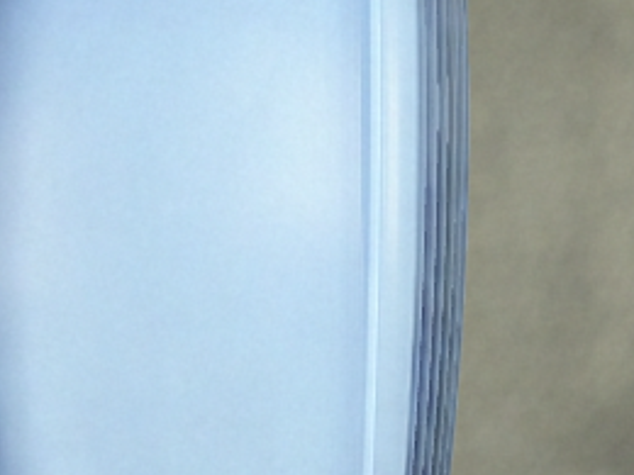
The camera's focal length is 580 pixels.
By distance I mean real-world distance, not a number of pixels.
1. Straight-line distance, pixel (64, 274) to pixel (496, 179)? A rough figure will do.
5 inches.
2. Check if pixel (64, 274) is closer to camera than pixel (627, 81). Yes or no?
No.
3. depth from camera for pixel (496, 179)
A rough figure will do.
6 inches.
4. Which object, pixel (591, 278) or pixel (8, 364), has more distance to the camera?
Pixel (8, 364).
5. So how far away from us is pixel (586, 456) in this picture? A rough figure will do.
6 inches.
